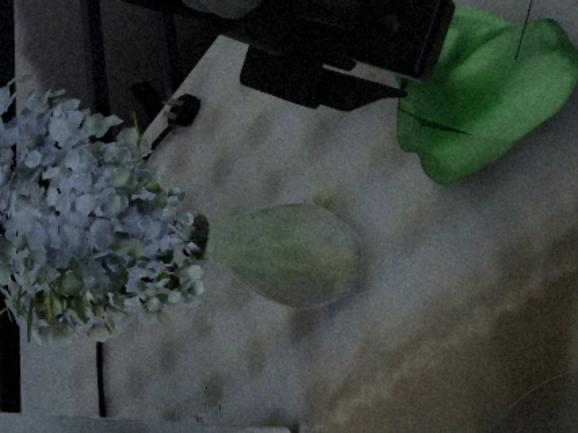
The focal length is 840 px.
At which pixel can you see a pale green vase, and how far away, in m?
[268, 256], 0.634 m

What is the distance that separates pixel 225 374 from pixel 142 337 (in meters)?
0.189

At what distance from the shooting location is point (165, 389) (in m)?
0.905

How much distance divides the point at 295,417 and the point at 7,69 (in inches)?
41.25

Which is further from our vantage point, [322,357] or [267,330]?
[267,330]

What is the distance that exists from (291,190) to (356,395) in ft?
0.701

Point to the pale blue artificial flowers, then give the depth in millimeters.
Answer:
(108, 233), 478 millimeters

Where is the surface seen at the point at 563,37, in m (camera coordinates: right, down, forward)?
(0.176, -0.115, 0.538)

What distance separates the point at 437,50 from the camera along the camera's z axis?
0.407m

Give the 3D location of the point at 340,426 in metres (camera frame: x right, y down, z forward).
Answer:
(0.041, 0.166, 0.666)

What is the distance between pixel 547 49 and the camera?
52.5 centimetres

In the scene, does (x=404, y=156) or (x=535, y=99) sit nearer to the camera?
(x=535, y=99)

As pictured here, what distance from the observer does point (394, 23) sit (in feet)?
1.311

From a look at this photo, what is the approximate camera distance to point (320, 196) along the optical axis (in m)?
0.746

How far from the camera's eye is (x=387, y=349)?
2.096ft

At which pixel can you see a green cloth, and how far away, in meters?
[471, 110], 0.529 meters

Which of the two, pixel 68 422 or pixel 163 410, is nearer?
pixel 68 422

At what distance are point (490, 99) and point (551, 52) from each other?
48 mm

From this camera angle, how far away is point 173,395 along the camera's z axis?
888 millimetres

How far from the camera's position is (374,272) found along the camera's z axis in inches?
26.31
